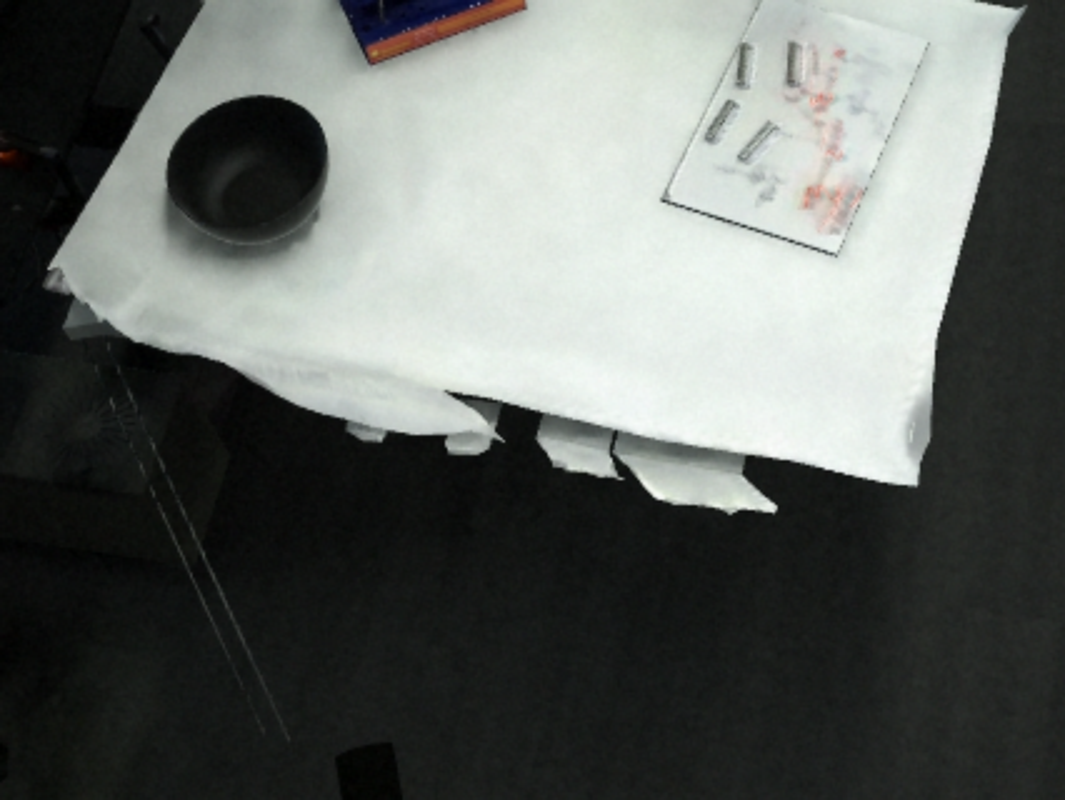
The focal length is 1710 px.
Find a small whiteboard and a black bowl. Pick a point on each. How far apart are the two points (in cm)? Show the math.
Small whiteboard: pixel (851, 118), depth ≈ 183.0 cm
Black bowl: pixel (253, 198), depth ≈ 182.1 cm
Difference across the image ≈ 64.5 cm
Depth difference = 183.0 - 182.1 = 0.9 cm
Distance = √(difference across the image² + depth difference²) = √(64.5² + 0.9²) = 64.5 cm
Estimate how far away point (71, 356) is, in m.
2.487
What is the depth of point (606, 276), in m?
1.757
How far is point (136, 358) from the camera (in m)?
2.480
